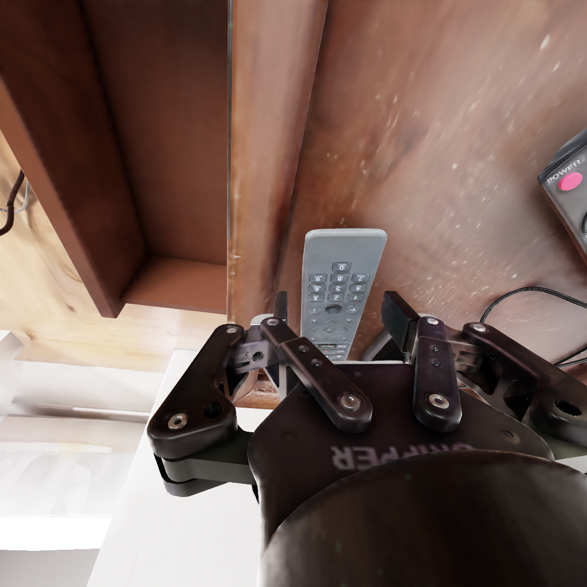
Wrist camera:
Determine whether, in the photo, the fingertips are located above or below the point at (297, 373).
above

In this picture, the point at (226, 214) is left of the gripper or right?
left

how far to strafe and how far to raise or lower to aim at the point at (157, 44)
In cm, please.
left: 12.7 cm, up: 16.5 cm

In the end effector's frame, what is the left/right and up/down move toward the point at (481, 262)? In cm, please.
right: 10.8 cm, up: 2.0 cm

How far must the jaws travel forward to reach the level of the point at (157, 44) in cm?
9.7 cm

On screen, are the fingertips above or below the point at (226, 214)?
below

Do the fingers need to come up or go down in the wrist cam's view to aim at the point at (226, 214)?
up

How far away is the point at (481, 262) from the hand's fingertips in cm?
11.2 cm

